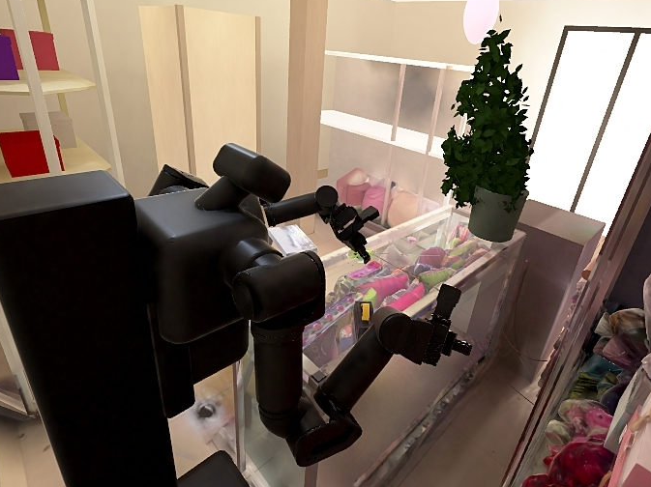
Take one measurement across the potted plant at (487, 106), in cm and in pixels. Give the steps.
True size ≈ 93.2 cm
Edge pixels: (487, 31), (487, 240)
Size in the image = 240 − 31 = 209 px
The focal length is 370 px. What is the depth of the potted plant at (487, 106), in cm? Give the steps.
Depth = focal length × true size ÷ size in the image = 370 × 93.2 ÷ 209 = 165.0 cm
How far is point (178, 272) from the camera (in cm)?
59.4
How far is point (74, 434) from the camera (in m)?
0.623
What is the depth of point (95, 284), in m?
0.561
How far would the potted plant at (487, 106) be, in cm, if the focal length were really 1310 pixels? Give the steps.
Depth = focal length × true size ÷ size in the image = 1310 × 93.2 ÷ 209 = 584.2 cm
